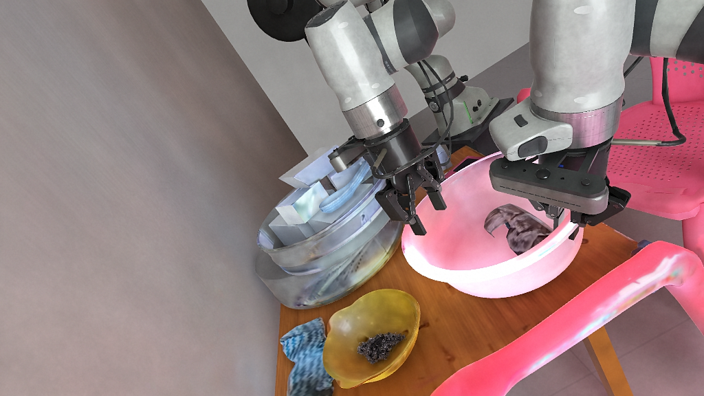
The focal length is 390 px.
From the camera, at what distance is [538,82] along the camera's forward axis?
0.402m

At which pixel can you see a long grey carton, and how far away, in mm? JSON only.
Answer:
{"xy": [312, 172], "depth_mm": 821}

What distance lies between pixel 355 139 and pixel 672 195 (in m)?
0.645

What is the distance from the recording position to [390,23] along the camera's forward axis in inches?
22.08

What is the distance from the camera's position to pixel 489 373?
1.419 feet

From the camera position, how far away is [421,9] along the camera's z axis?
1.818 feet

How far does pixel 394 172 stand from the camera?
0.492 meters

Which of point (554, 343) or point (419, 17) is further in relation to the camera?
point (419, 17)

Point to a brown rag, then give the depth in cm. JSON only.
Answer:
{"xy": [525, 222], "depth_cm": 68.9}

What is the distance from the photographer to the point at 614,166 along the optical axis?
943mm

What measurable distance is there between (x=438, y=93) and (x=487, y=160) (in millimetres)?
461

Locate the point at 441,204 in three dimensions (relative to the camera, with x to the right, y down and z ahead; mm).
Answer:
(150, 11, 649)

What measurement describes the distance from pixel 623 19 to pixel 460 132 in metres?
0.890

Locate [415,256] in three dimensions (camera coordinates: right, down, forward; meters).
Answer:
(0.111, 0.101, 0.671)

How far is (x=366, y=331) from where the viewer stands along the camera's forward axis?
0.719 meters

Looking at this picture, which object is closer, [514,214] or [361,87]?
[361,87]

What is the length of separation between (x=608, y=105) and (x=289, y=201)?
603mm

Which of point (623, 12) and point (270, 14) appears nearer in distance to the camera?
point (623, 12)

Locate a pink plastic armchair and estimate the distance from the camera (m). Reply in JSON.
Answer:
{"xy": [676, 274], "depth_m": 0.453}

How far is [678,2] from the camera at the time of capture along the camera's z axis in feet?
1.117
